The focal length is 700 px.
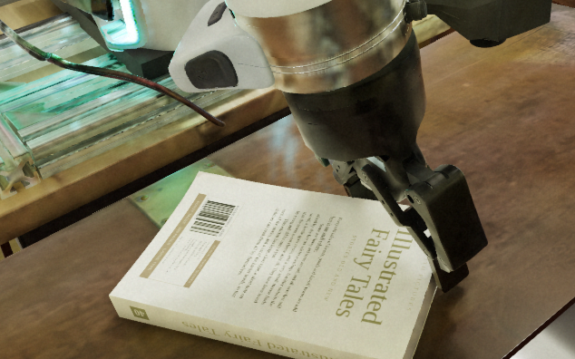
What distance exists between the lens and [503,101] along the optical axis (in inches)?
25.06

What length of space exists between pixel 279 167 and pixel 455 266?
0.793 ft

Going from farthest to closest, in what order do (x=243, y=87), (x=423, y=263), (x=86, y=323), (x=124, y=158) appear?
(x=124, y=158) → (x=86, y=323) → (x=423, y=263) → (x=243, y=87)

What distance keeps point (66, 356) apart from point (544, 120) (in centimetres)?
42.5

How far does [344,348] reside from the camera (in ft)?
1.32

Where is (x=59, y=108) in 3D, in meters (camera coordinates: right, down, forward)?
(-0.233, -0.073, 0.723)

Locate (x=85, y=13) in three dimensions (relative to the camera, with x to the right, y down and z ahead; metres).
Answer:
(-0.224, -0.185, 0.782)

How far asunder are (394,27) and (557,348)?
0.21 meters

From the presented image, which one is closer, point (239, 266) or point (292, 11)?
point (292, 11)

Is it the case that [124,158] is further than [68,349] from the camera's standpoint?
Yes

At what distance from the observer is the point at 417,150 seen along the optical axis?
39.2 centimetres

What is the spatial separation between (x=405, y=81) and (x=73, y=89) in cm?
44.5

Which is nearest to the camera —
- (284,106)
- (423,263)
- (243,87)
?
(243,87)

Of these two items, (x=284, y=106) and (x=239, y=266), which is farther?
(x=284, y=106)

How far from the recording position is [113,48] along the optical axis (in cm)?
71.6

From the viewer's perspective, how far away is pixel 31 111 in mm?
696

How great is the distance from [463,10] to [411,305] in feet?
0.57

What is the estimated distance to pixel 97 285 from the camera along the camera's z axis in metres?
0.51

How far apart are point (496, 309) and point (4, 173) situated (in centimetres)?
43.5

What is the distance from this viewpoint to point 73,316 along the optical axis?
0.49 metres

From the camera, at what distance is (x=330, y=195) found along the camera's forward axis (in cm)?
50.5

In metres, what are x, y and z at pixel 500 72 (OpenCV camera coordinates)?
(0.209, -0.106, 0.684)

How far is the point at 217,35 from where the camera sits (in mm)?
362
